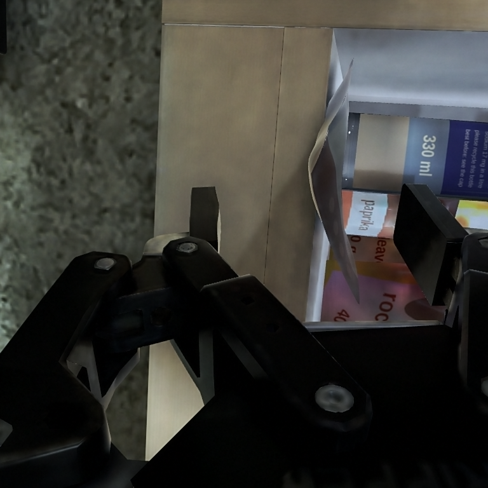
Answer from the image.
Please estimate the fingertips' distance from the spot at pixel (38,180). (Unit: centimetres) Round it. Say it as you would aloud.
Forty-three centimetres.

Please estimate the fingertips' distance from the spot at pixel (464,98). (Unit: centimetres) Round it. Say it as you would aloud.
Twenty-six centimetres.

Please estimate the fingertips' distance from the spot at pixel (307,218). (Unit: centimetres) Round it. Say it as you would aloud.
Three centimetres.

